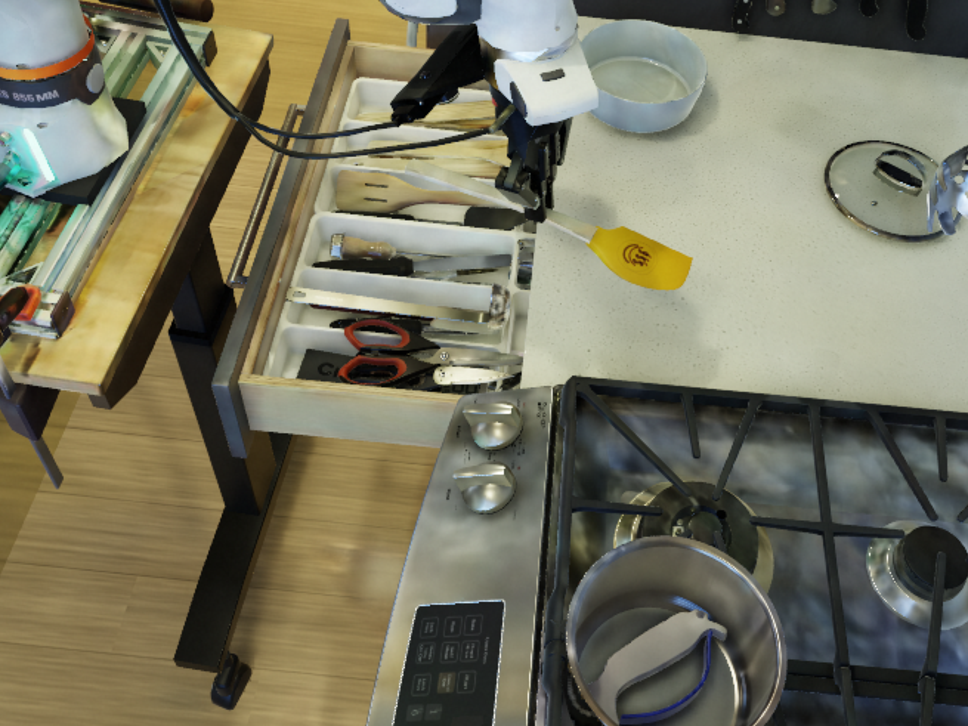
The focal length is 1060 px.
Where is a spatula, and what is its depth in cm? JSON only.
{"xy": [637, 269], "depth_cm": 105.7}
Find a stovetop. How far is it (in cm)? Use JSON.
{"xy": [577, 383], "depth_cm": 108.7}
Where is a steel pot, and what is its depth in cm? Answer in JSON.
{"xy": [757, 646], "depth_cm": 85.9}
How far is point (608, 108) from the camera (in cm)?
137.6
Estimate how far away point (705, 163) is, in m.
1.39
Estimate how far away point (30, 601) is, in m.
1.83
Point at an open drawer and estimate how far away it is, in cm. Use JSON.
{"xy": [358, 407], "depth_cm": 120.7}
